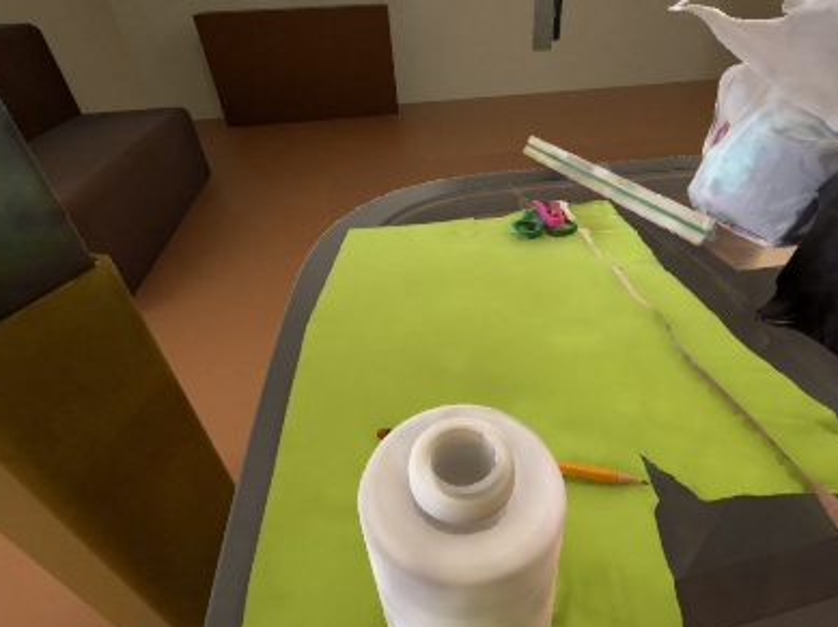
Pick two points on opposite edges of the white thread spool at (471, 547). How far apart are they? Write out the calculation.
Real size ≈ 4.3 cm
Edges: (366, 547), (559, 547)
Size in the image = 559 - 366 = 193 px
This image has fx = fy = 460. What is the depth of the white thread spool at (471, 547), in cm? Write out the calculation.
Distance = focal length * real size / size in the image = 460 * 4.3 / 193 = 10.2 cm
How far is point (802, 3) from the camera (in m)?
0.38
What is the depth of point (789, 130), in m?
0.40
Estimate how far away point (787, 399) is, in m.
0.27
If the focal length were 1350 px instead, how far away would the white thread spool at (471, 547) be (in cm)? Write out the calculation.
Distance = focal length * real size / size in the image = 1350 * 4.3 / 193 = 30.1 cm
